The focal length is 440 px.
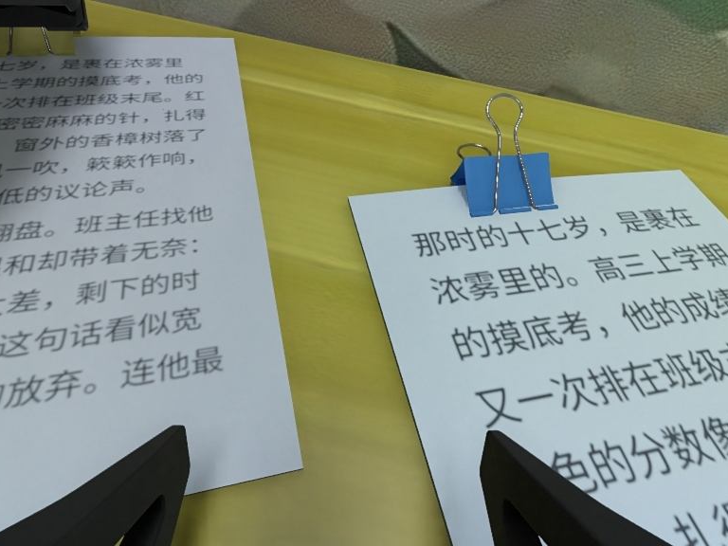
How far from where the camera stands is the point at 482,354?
0.577 feet

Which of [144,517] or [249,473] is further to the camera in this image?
[249,473]

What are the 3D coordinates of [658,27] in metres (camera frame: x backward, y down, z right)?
(-0.277, -0.153, 0.184)

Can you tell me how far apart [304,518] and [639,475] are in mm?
116

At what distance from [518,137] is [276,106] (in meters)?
0.153

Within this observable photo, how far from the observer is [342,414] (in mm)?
157

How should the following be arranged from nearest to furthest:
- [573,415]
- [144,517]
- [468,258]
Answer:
[144,517] < [573,415] < [468,258]

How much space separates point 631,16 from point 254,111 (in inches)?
9.49

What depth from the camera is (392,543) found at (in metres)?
0.135

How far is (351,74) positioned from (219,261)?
0.598ft

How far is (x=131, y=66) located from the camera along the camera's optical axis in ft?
0.894

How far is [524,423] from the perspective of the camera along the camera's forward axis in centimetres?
16.1

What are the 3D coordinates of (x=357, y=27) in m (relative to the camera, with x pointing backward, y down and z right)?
(-0.306, -0.173, -0.005)

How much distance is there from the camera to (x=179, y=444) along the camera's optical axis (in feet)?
0.320

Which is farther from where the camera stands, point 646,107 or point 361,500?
point 646,107

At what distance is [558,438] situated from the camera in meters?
0.159

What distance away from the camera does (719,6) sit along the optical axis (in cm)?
26.2
